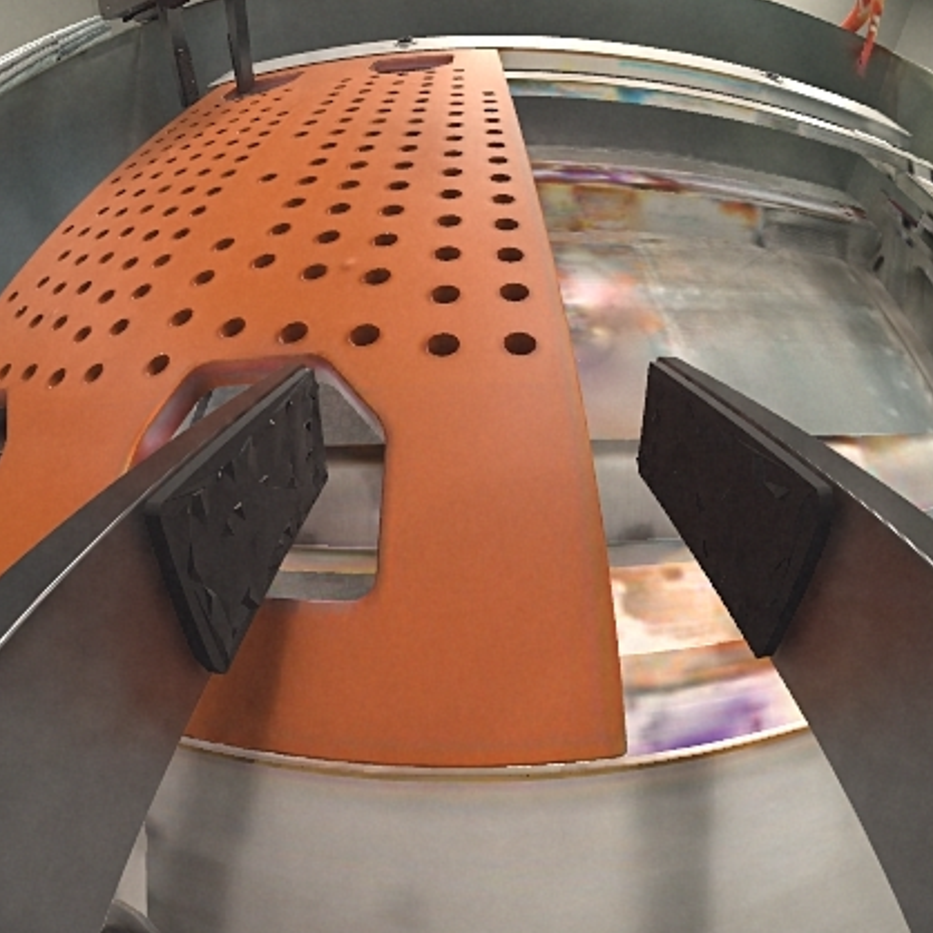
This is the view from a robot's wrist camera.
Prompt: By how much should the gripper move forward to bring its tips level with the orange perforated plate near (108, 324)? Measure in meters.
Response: Looks like 0.045 meters.

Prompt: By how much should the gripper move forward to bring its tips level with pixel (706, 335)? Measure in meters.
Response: Looks like 0.262 meters.

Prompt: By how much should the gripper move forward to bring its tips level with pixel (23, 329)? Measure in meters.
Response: Looks like 0.053 meters.

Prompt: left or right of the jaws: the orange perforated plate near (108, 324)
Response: Easy: left.

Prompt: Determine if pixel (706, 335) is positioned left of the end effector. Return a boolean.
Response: false

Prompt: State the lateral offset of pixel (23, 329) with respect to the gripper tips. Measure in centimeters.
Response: Maybe 17.1 centimeters left.

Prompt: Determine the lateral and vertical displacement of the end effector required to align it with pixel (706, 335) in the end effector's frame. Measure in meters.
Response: You'd move 0.176 meters right and 0.025 meters down.

